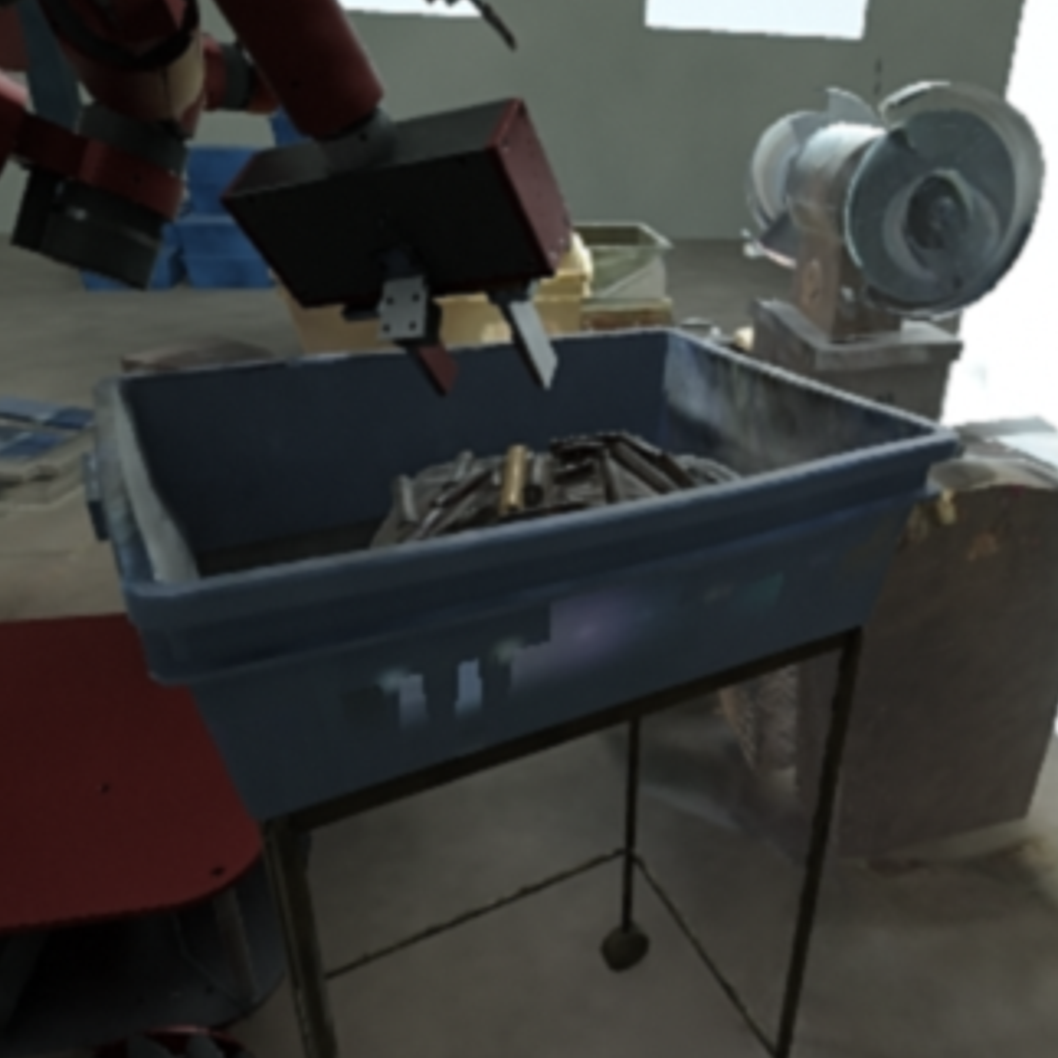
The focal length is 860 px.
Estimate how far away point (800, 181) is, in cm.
125.8
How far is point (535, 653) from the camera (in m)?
0.456
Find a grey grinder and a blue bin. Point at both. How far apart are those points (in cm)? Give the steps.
Grey grinder: pixel (944, 194), depth ≈ 104.0 cm
Blue bin: pixel (247, 473), depth ≈ 65.6 cm
Gap across the image ≈ 75.3 cm
Depth gap = 104.0 - 65.6 = 38.4 cm
Straight-line distance = √(gap across the image² + depth gap²) = √(75.3² + 38.4²) = 84.5 cm
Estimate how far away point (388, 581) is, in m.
0.375
